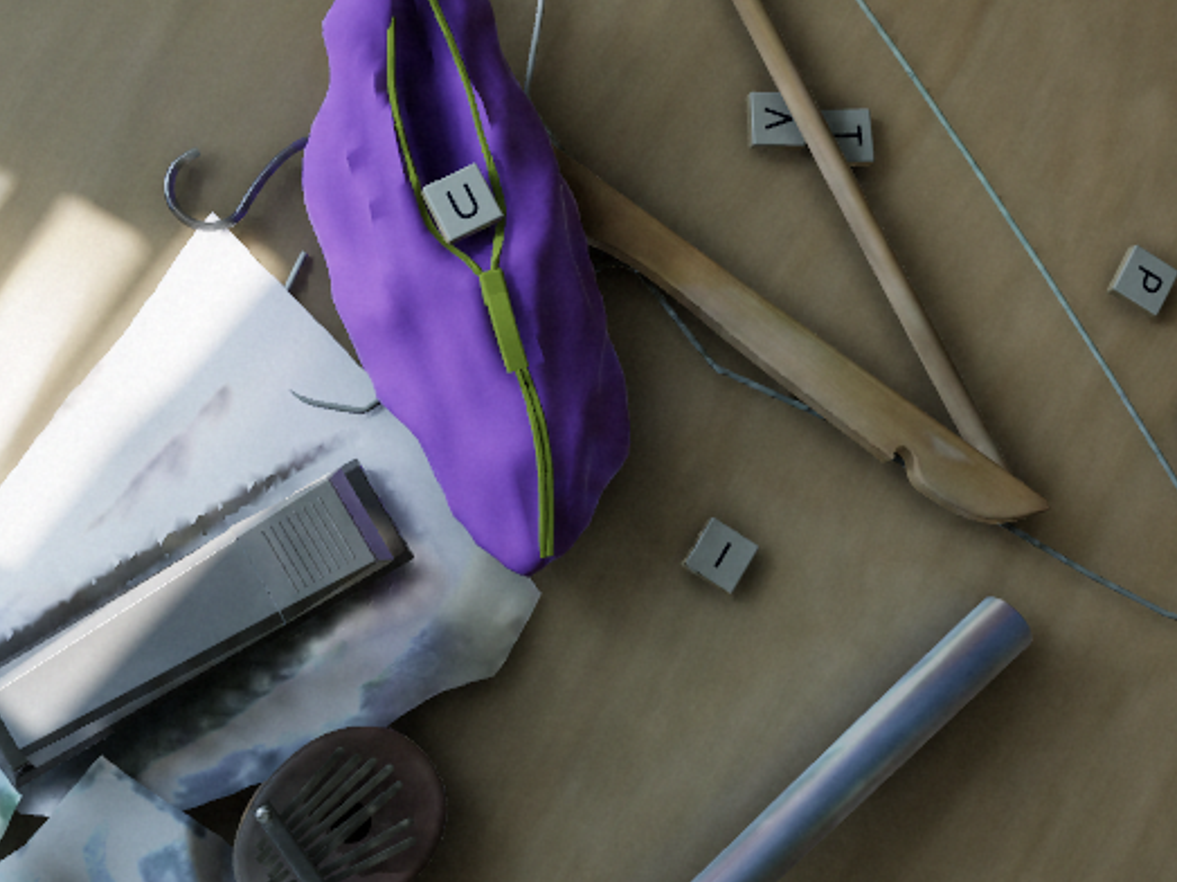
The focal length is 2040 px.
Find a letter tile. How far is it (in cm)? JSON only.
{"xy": [1135, 271], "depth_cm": 71.5}
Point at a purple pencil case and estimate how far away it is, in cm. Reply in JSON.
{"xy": [430, 59], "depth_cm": 64.3}
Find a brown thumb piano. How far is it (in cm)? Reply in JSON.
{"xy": [316, 860], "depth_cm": 62.8}
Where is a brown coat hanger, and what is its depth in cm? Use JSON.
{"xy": [847, 397], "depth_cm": 67.9}
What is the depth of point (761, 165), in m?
0.70
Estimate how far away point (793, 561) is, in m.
0.69
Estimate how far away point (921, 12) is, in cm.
72.1
